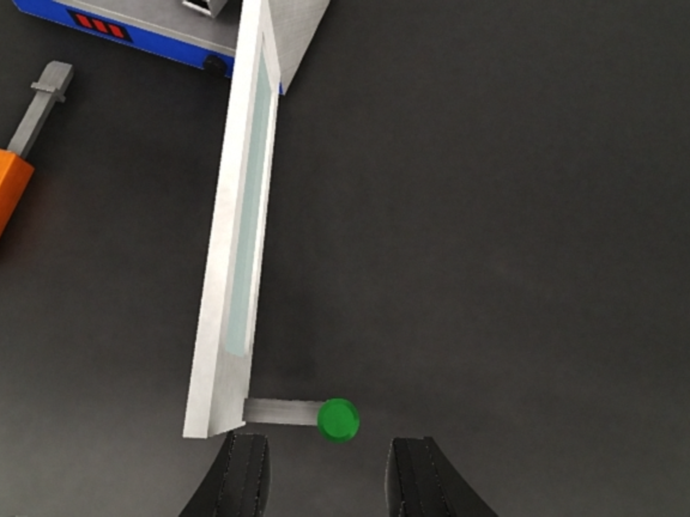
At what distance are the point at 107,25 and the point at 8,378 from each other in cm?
22.4

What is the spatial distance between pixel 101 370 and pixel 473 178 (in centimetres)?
24.3

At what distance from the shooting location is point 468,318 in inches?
9.84

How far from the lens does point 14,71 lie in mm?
292

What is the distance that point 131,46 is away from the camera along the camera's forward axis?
0.294 m

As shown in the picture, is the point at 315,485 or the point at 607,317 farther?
the point at 607,317

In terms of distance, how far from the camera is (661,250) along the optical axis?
265 mm

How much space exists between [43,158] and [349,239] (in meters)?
0.201

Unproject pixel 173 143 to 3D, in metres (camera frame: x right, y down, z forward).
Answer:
(-0.110, -0.074, 0.279)

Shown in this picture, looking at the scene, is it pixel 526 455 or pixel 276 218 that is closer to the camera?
pixel 526 455

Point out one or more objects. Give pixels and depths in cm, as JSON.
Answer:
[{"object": "oven", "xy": [219, 46], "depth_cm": 26.2}]

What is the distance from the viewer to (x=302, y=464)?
226mm

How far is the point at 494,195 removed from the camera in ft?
0.895

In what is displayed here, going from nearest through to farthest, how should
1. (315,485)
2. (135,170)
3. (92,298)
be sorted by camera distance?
(315,485) → (92,298) → (135,170)

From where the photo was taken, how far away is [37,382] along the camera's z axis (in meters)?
0.234

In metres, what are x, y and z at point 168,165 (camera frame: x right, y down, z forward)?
(-0.111, -0.059, 0.274)

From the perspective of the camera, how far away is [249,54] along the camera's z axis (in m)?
0.187

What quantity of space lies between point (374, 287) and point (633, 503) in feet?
0.550
